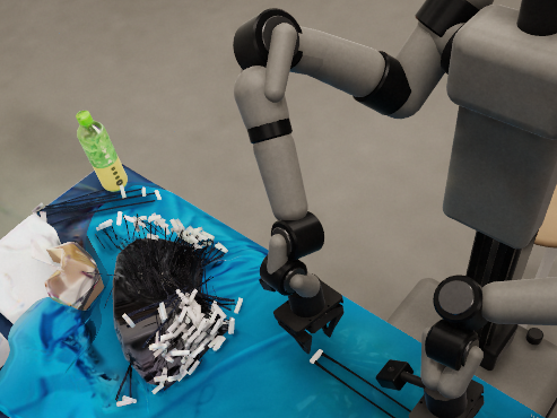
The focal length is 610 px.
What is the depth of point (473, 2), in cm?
91.4
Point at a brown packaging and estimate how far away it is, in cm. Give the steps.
Pixel: (70, 252)
Endpoints: (45, 286), (98, 268)
Size in pixels = √((98 - 45)² + (286 - 268)²) = 56 px
True size ≈ 10.5 cm
Depth = focal length × true size / size in pixels = 610 × 10.5 / 56 = 114.4 cm
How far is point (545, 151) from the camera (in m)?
0.927
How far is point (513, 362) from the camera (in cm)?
163.1
